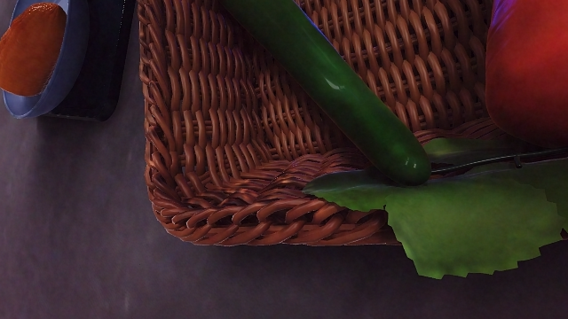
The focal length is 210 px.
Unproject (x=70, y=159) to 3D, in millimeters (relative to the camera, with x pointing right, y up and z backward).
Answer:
(-265, 1, -258)

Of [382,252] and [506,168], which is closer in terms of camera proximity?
[506,168]

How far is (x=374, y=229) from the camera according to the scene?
2.00 inches

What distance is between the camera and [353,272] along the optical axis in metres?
0.111

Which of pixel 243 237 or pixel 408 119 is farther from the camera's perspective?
pixel 408 119

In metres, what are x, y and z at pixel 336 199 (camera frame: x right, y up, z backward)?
(0.014, -0.010, -0.054)

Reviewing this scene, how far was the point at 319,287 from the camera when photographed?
0.118 metres

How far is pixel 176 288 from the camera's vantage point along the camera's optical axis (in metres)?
0.165

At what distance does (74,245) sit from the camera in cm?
23.7

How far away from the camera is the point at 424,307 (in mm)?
97

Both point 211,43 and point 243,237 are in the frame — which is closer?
point 243,237

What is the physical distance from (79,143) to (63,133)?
0.049 m

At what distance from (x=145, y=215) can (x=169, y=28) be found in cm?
15.8

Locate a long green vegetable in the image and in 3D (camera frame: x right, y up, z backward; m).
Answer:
(401,159), at (0.028, 0.000, -0.049)

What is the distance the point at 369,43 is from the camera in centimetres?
10.2

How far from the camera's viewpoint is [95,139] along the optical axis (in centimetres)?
23.6

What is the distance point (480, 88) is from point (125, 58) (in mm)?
297

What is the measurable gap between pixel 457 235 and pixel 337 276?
93 millimetres
